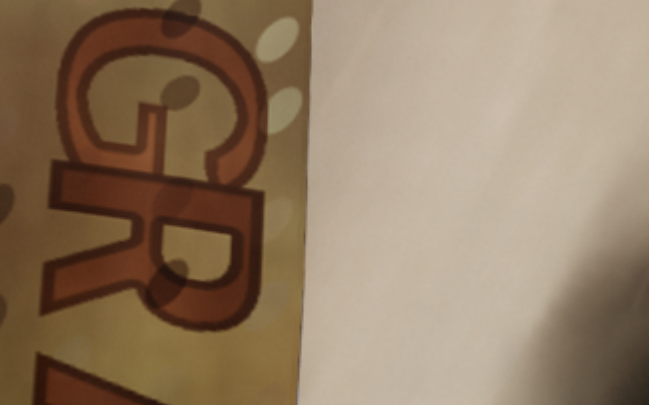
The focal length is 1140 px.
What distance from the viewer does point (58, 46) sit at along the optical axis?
0.273 ft

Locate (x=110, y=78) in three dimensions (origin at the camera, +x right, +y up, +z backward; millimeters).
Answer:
(-15, 9, -83)

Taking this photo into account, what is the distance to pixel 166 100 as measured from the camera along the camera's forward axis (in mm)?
83

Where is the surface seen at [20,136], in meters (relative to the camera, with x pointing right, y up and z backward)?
(-0.022, 0.005, -0.082)

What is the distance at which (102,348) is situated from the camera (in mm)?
78

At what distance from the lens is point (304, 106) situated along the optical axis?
0.084 meters

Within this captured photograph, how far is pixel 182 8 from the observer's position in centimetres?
8.5

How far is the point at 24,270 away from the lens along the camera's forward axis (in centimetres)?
7.9

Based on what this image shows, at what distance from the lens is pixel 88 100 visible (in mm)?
82

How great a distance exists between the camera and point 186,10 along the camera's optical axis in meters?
0.084

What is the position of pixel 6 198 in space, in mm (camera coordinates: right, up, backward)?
(-22, 0, -81)

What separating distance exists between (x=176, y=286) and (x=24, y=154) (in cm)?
1.4

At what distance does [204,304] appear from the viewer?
80mm
